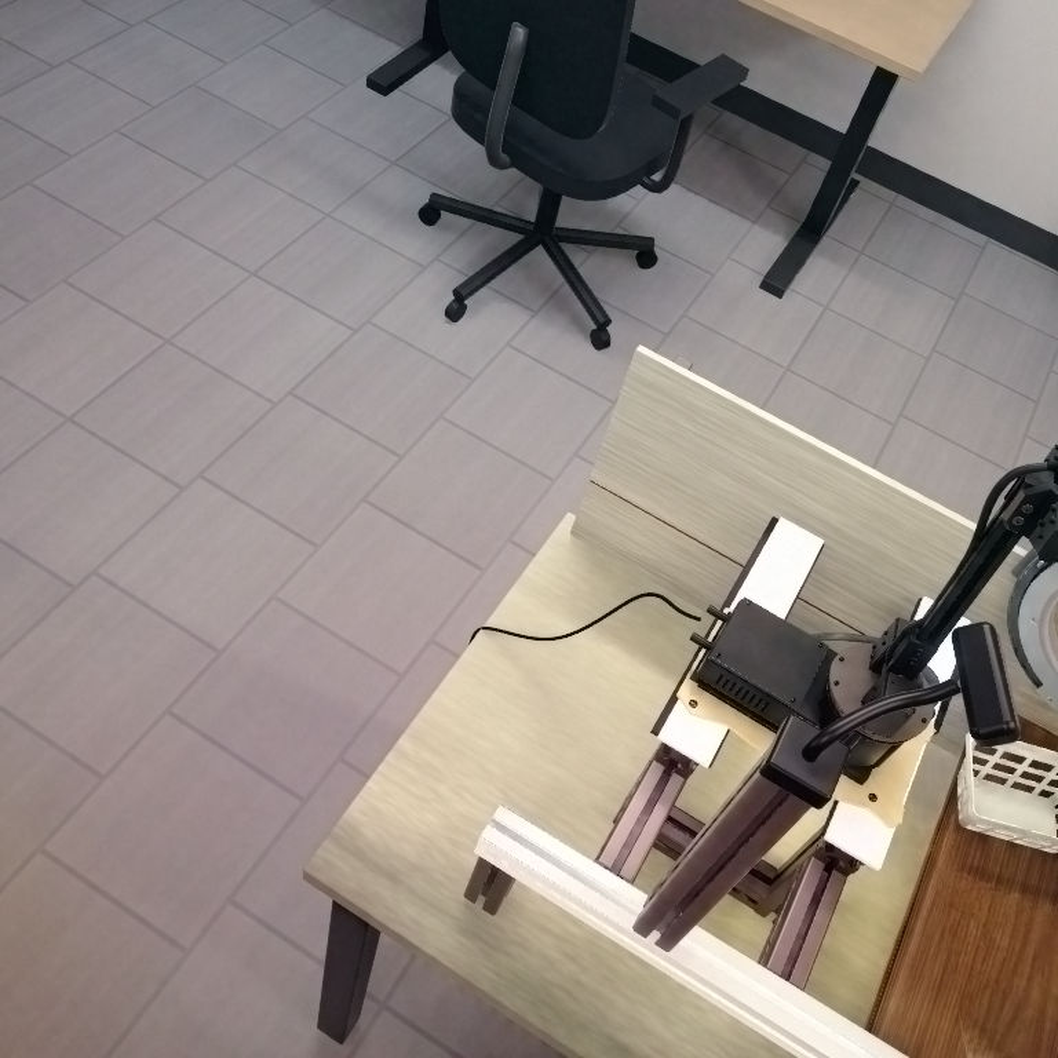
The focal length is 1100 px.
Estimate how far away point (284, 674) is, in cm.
206.8
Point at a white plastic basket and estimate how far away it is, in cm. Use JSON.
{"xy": [1018, 807], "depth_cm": 117.1}
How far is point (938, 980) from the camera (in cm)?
104.5
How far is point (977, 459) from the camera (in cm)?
276.6
